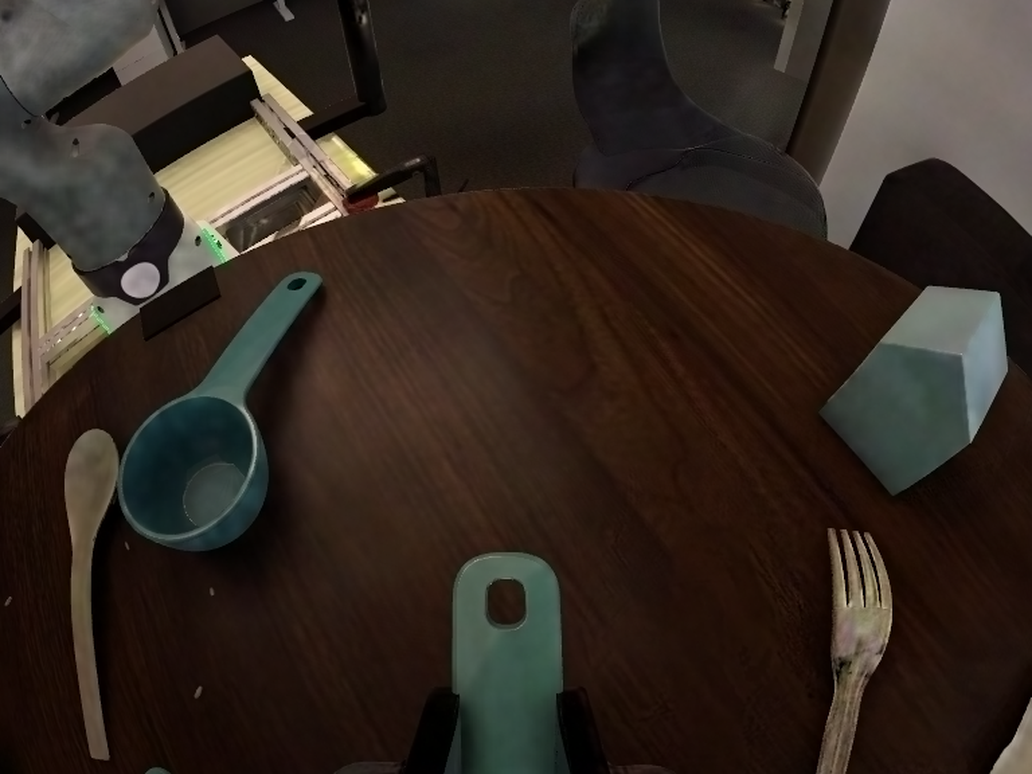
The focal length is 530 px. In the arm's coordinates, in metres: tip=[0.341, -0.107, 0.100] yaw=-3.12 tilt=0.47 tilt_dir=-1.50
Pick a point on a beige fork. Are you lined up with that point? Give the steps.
Beige fork: pixel (857, 653)
Where the gripper would land: (515, 703)
Gap right in the image ≈ 0.119 m
Gap up in the image ≈ 0.004 m
Image right, in the arm's axes = (cos(yaw), sin(yaw)) = (cos(-3.12), sin(-3.12)) = (-1.000, -0.022)
Image up, in the arm's axes = (-sin(yaw), cos(yaw)) = (0.022, -1.000)
Move = gap right × image right + gap up × image up = 0.119 × (-1.000, -0.022) + 0.004 × (0.022, -1.000) = (-0.119, -0.007) m
Goal = tip + move = (0.341, -0.107) + (-0.119, -0.007) = (0.222, -0.114) m
Length of the move = √((-0.119)² + (-0.007)²) = 0.119 m
Lined up (within 0.02 m)? 0.119 ≥ 0.02, so no
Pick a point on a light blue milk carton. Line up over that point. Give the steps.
Light blue milk carton: pixel (919, 427)
Where the gripper would land: (515, 703)
Gap right in the image ≈ 0.148 m
Gap up in the image ≈ 0.078 m
Image right, in the arm's axes = (cos(yaw), sin(yaw)) = (cos(-3.12), sin(-3.12)) = (-1.000, -0.022)
Image up, in the arm's axes = (-sin(yaw), cos(yaw)) = (0.022, -1.000)
Move = gap right × image right + gap up × image up = 0.148 × (-1.000, -0.022) + 0.078 × (0.022, -1.000) = (-0.146, -0.081) m
Goal = tip + move = (0.341, -0.107) + (-0.146, -0.081) = (0.195, -0.188) m
Length of the move = √((-0.146)² + (-0.081)²) = 0.167 m
Lined up before moving (within 0.02 m)? 0.167 ≥ 0.02, so no
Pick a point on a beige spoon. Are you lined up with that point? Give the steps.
Beige spoon: pixel (83, 466)
Where the gripper would land: (515, 703)
Gap right in the image ≈ -0.203 m
Gap up in the image ≈ 0.074 m
Image right, in the arm's axes = (cos(yaw), sin(yaw)) = (cos(-3.12), sin(-3.12)) = (-1.000, -0.022)
Image up, in the arm's axes = (-sin(yaw), cos(yaw)) = (0.022, -1.000)
Move = gap right × image right + gap up × image up = -0.203 × (-1.000, -0.022) + 0.074 × (0.022, -1.000) = (0.205, -0.070) m
Goal = tip + move = (0.341, -0.107) + (0.205, -0.070) = (0.546, -0.177) m
Length of the move = √(0.205² + (-0.070)²) = 0.217 m
Lined up (within 0.02 m)? 0.217 ≥ 0.02, so no
